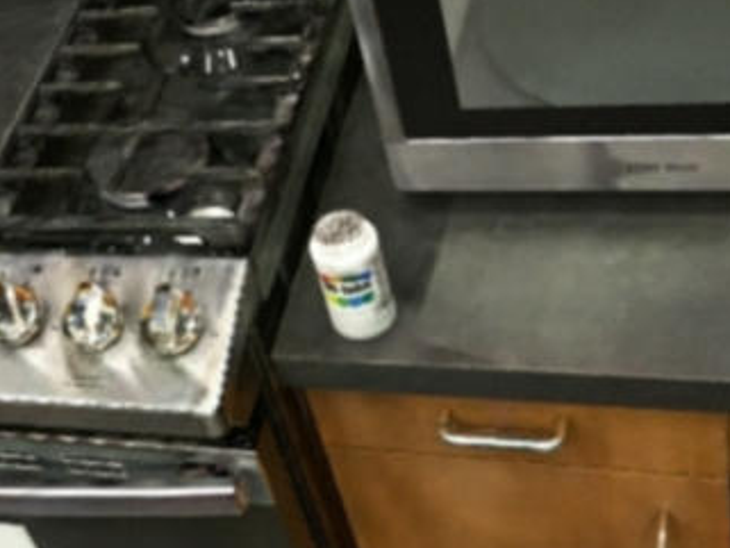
i need the depth for the surface at (672, 337)
I need it in feet. Leave out the unit. 3.7
I want to know how far the surface at (255, 471) is from the camera. I need it in feet. Leave out the unit. 4.0
I want to know how far the surface at (167, 96) is from the camera. I need it in feet. Leave out the unit. 4.6
How far into the scene is the surface at (508, 512), counting from the camera (feet)? Leave out the unit. 4.4
Along the viewing direction, how far away is the surface at (624, 228) (feet)? Leave out the unit. 4.0
In terms of distance to the camera, which is greater: the surface at (158, 546) or the surface at (542, 387)? surface at (158, 546)
How far apart, point to point, are the surface at (624, 228) and the surface at (542, 387) (feet)? Leave out the unit. 0.5
